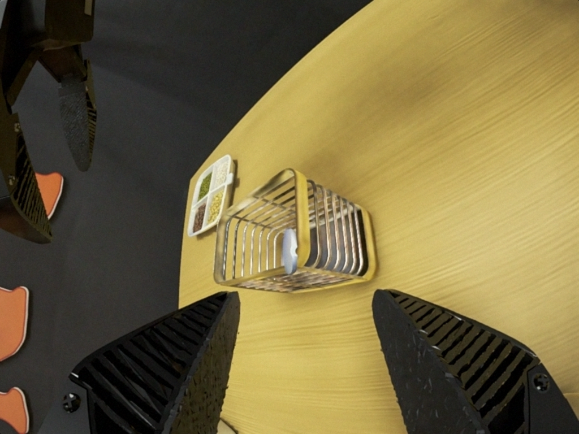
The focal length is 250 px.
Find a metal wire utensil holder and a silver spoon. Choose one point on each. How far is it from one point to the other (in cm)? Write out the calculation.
Metal wire utensil holder: pixel (346, 262), depth ~ 17.6 cm
Silver spoon: pixel (289, 264), depth ~ 9.1 cm
Difference in the image plane ~ 4.5 cm
Depth difference = 17.6 - 9.1 = 8.5 cm
Distance = sqrt(difference in the image plane**2 + depth difference**2) = sqrt(4.5**2 + 8.5**2) = 9.6 cm
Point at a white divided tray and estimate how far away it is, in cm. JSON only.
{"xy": [219, 188], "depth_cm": 47.1}
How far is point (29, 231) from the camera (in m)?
0.077
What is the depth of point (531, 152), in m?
0.124
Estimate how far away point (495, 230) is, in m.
0.141
